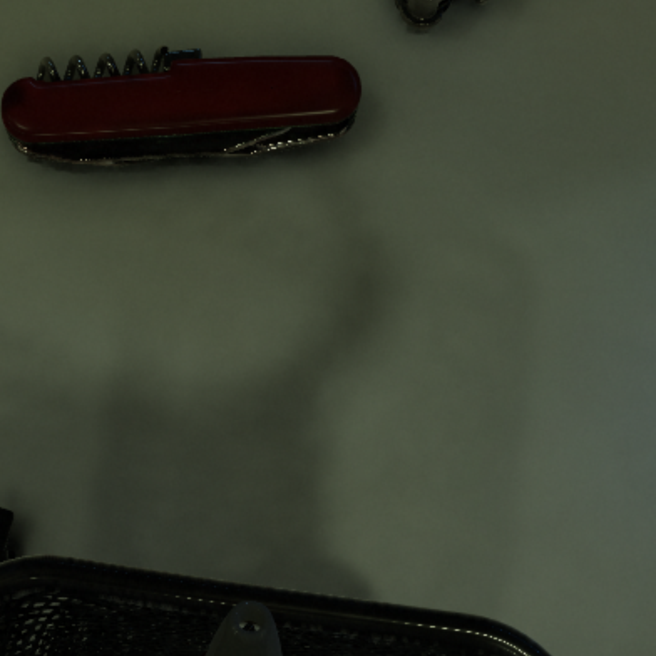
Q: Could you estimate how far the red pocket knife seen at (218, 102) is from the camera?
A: approx. 30 centimeters
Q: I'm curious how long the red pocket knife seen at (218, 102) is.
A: approx. 9 centimeters
